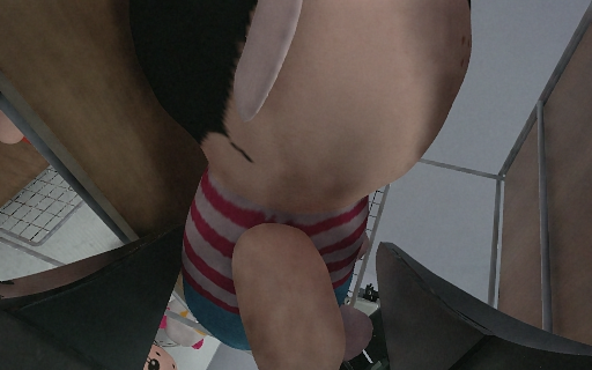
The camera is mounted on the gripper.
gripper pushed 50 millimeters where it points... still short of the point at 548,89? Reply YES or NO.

YES.

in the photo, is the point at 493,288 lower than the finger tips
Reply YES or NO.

YES.

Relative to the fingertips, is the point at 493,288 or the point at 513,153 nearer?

The point at 493,288.

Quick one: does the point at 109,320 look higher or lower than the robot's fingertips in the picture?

Lower.

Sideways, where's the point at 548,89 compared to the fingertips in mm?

Right 158 millimeters.

